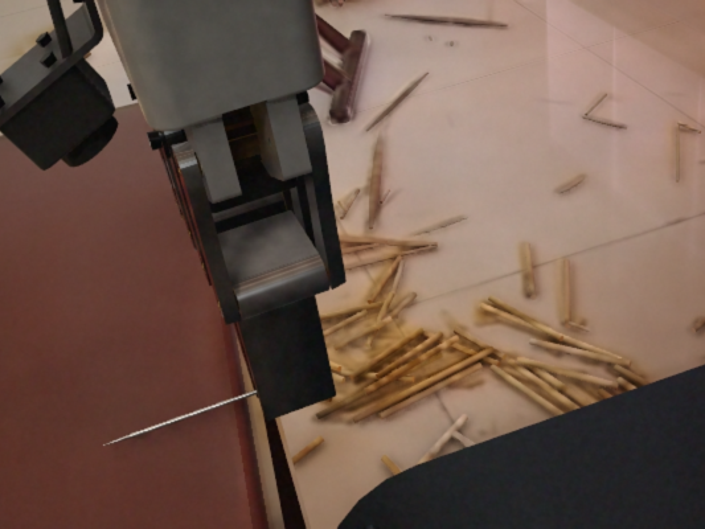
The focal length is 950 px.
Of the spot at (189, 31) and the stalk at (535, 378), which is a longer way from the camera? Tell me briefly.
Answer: It would be the stalk at (535, 378).
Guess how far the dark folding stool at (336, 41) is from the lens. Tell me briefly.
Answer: The depth is 1585 millimeters.
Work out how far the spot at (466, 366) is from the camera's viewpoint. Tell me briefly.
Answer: That's 948 millimeters.
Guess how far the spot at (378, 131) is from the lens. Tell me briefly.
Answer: About 1397 millimeters from the camera.
